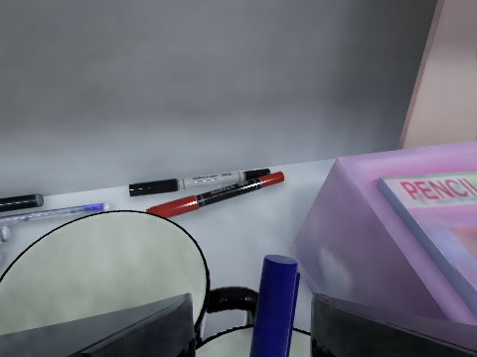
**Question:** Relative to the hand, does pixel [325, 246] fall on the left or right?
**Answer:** right

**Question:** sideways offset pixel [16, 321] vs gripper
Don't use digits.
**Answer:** left by one hundred four millimetres

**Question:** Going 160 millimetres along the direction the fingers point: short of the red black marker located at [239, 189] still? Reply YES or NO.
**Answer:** YES

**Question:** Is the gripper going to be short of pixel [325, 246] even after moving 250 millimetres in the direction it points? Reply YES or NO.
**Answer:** NO

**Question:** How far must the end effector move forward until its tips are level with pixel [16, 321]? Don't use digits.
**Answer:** sixty-five millimetres

